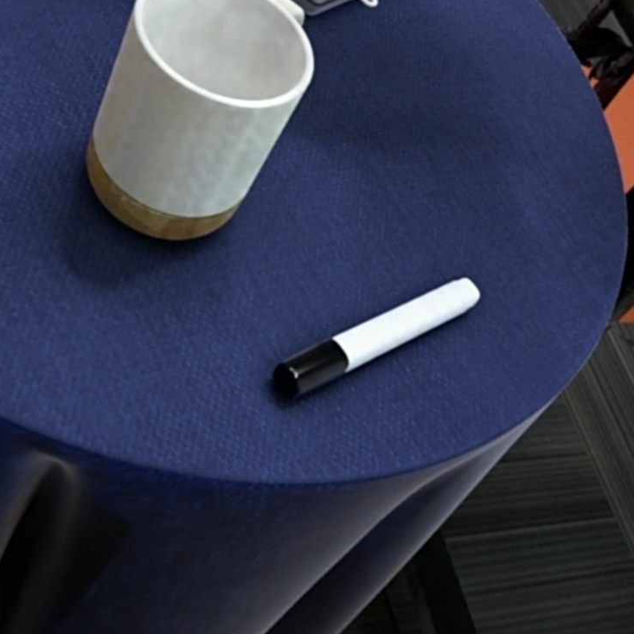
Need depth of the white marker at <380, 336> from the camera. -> roughly 55.9 centimetres
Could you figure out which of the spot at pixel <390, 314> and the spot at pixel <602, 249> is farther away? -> the spot at pixel <602, 249>
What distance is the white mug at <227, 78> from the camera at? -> roughly 55.8 centimetres
